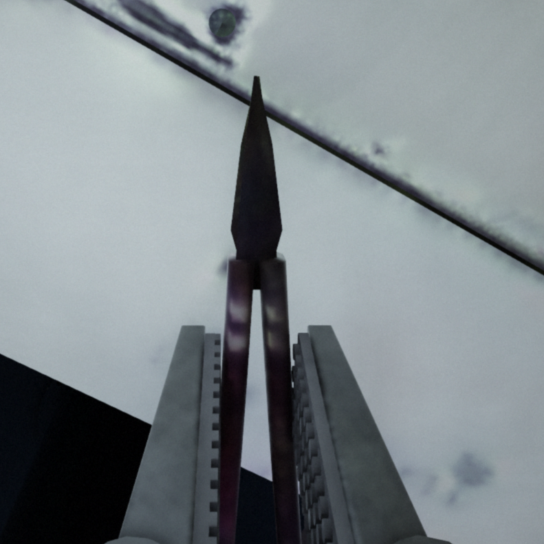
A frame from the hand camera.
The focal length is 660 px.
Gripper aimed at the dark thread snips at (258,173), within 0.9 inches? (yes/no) no
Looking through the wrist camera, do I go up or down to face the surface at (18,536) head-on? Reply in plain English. Down, as the camera sees it.
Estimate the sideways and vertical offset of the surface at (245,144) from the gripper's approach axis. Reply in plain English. It's 0.1 inches left and 1.9 inches up.
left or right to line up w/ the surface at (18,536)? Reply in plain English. My answer: left.
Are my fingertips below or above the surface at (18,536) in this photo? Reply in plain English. In the photo, the fingertips are above the surface at (18,536).
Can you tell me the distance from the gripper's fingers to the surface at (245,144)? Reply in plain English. roughly 1.9 inches
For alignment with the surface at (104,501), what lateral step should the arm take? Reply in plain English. Something like 4.1 inches left.
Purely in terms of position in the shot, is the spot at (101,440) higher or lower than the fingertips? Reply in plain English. The spot at (101,440) is lower in the shot.
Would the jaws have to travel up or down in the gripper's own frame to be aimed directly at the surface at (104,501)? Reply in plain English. Go down.
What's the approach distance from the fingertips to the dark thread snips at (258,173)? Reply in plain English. I'd say 0.3 inches.
